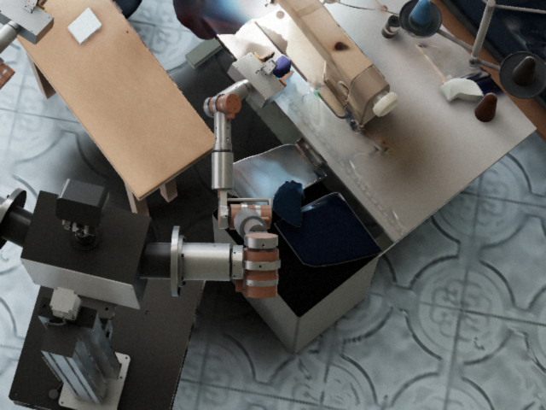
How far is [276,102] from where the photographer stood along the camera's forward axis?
446.8 centimetres

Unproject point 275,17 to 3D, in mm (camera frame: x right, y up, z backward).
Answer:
(6, 544, -4537)

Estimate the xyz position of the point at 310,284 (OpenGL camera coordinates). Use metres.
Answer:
(0.108, -0.227, -4.453)

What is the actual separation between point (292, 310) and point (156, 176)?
0.598 meters

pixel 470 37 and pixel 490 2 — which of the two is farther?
pixel 470 37

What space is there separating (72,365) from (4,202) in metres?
0.441

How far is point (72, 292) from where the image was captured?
12.202 feet

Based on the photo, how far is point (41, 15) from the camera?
4294 mm

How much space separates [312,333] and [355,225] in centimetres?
55.8

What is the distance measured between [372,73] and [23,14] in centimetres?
97.0

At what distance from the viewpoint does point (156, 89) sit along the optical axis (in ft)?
15.528

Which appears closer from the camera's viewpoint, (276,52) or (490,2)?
(490,2)

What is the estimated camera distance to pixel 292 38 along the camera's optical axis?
4.520 meters

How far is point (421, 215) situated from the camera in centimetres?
438.4

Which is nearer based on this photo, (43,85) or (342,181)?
(342,181)

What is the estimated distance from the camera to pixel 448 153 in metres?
4.435

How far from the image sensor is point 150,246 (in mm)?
3891
